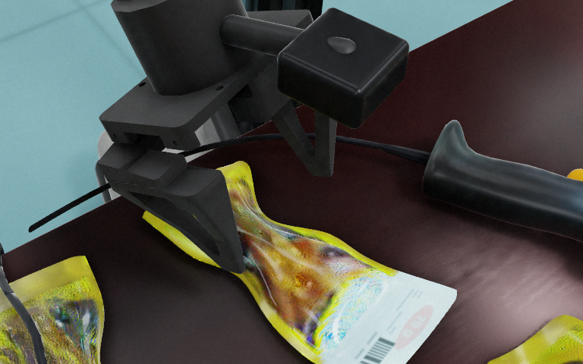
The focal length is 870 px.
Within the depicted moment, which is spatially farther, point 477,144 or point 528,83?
point 528,83

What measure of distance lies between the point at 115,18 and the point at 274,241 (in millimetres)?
1372

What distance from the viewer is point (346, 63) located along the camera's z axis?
35.2cm

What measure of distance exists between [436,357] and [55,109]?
4.144ft

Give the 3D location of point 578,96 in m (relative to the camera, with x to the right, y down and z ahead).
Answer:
(0.201, -0.060, 0.611)

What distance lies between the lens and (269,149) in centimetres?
56.3

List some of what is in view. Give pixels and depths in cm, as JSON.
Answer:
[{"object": "black cable", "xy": [36, 338], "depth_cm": 42.3}, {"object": "handheld scanner", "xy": [551, 208], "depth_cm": 50.1}]

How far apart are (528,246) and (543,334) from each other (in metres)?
0.064

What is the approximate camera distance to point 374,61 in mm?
353

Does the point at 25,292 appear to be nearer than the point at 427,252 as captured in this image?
Yes

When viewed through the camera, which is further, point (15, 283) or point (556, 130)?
point (556, 130)

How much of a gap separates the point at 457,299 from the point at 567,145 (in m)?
0.151

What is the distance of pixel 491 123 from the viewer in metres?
0.589

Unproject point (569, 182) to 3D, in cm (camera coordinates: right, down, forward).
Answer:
(16.3, 0.0, 50.9)

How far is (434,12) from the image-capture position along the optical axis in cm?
184.3

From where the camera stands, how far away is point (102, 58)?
169.8cm

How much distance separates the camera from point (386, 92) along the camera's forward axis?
14.33 inches

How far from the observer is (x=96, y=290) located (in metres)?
0.482
